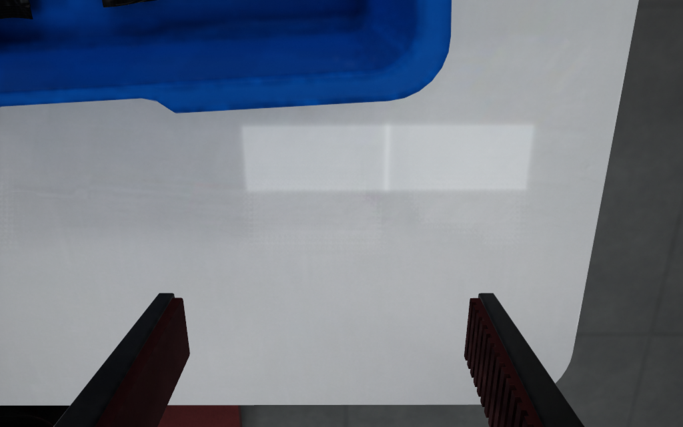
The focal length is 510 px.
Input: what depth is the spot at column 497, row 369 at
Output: 128 mm
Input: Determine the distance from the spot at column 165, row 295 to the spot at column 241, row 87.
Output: 92 mm
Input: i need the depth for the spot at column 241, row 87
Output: 206 mm
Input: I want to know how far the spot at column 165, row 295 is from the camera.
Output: 155 mm
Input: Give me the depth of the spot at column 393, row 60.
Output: 206 mm
